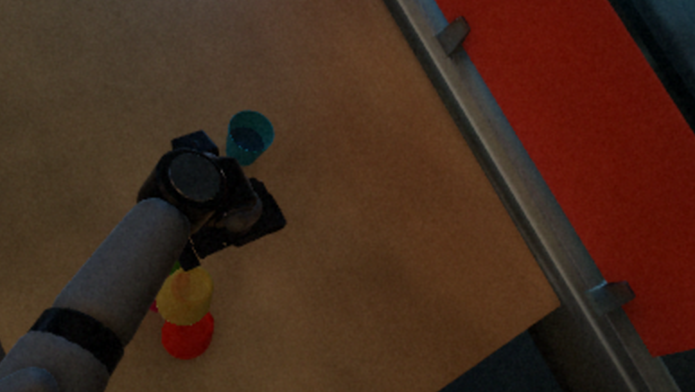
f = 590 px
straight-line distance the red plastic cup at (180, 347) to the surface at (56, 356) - 491 mm
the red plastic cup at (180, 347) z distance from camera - 855 mm
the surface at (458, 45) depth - 1266 mm
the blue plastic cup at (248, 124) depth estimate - 1043 mm
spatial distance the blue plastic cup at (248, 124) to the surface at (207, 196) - 552 mm
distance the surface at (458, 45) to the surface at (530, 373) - 1238 mm
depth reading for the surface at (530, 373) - 1996 mm
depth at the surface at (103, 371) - 403 mm
